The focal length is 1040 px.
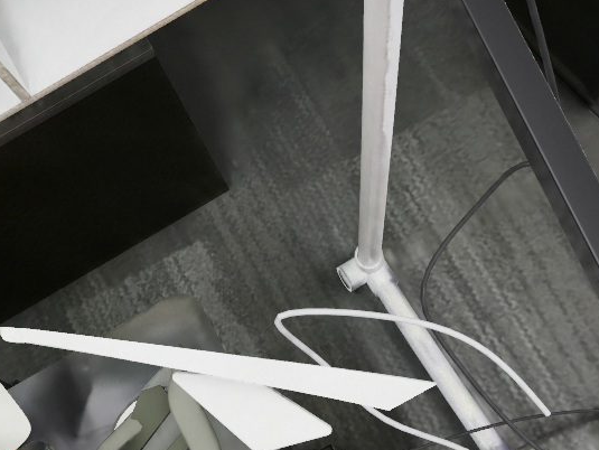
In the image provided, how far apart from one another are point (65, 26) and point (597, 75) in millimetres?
787

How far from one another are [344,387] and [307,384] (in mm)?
23

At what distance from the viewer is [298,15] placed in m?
1.70

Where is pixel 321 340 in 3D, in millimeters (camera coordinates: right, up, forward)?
(33, -172, 1538)

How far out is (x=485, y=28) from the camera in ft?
1.61

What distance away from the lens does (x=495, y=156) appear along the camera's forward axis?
1.59m

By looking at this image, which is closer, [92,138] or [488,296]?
[92,138]

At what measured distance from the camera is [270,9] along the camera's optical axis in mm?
1714

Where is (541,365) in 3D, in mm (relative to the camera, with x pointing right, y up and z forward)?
(346, -201, 1491)

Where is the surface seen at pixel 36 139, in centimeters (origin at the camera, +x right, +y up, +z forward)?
(-30.7, 10.0, 121.1)

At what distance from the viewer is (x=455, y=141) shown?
63.29 inches

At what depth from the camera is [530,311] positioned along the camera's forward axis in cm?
151.6

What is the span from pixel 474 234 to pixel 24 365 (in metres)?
0.71

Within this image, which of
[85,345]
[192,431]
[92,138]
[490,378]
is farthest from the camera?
[490,378]

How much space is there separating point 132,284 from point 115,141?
1.146 ft

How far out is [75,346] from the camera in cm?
60.5

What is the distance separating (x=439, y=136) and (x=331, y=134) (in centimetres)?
16.6

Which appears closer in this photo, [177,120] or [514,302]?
[177,120]

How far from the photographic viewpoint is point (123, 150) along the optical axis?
1343 mm

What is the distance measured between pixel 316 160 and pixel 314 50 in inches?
7.40

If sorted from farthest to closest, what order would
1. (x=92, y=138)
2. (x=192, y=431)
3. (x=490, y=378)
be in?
1. (x=490, y=378)
2. (x=92, y=138)
3. (x=192, y=431)

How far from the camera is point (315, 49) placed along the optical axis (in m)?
1.68

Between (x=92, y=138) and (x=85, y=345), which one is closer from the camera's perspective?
(x=85, y=345)
